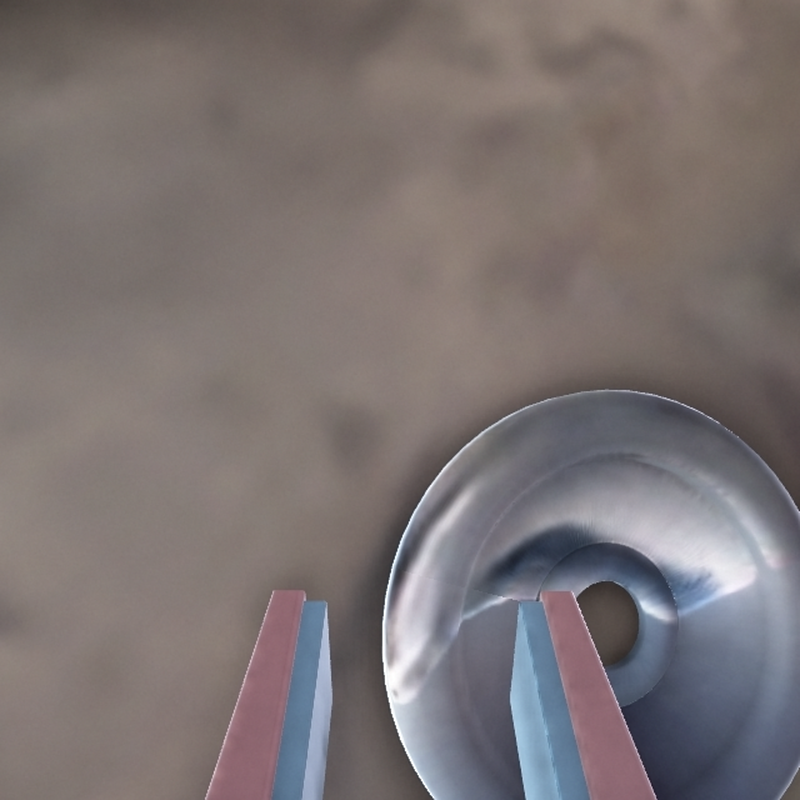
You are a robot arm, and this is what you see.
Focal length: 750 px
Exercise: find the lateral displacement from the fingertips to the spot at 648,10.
4.9 centimetres right, roughly.
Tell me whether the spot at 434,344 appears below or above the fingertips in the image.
The spot at 434,344 appears above the fingertips in the image.
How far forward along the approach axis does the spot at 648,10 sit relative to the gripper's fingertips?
Estimated 10.3 centimetres.
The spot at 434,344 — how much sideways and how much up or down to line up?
Adjust 0.3 centimetres right and 2.5 centimetres up.
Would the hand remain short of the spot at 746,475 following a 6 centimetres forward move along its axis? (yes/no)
no
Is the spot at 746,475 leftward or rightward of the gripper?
Easy: right.
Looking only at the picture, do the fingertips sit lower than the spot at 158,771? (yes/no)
No.
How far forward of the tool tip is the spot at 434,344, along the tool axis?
The spot at 434,344 is 5.2 centimetres ahead.
